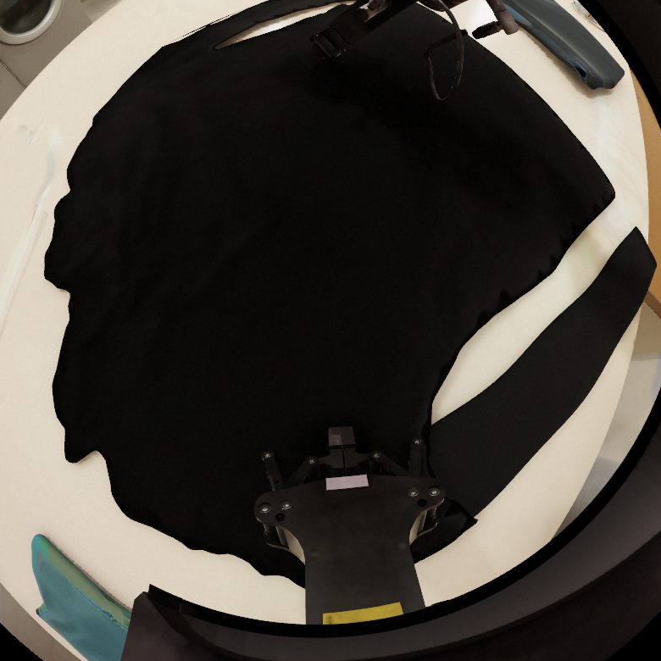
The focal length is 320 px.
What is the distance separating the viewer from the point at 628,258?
0.213 metres

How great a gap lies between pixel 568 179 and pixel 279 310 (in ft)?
0.953

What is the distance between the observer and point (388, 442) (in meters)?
0.197

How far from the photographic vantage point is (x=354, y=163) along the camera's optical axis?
216mm

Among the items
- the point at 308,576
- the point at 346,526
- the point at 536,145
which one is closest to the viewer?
the point at 308,576

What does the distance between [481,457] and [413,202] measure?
0.190 metres

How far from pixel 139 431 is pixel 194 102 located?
287 mm

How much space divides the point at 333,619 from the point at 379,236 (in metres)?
0.213

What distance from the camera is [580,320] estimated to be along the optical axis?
20.7 cm

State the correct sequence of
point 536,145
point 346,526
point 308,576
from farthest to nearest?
point 536,145
point 346,526
point 308,576

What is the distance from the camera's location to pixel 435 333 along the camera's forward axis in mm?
203

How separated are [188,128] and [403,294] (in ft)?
0.757

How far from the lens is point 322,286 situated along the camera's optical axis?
207 millimetres

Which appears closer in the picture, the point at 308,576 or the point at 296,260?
the point at 308,576

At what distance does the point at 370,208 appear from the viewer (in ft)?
0.694

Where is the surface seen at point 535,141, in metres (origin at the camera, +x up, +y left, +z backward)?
(0.174, -0.199, -0.221)

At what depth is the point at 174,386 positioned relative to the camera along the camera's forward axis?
0.656 feet

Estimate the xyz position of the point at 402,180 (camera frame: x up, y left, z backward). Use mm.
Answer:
(111, -55, -216)

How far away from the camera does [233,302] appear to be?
0.205 metres

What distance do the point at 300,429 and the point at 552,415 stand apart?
19.0 cm

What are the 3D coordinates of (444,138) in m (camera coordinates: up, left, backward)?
(0.155, -0.096, -0.216)

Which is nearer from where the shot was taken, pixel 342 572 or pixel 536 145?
pixel 342 572

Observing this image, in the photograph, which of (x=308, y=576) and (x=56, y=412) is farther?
(x=56, y=412)
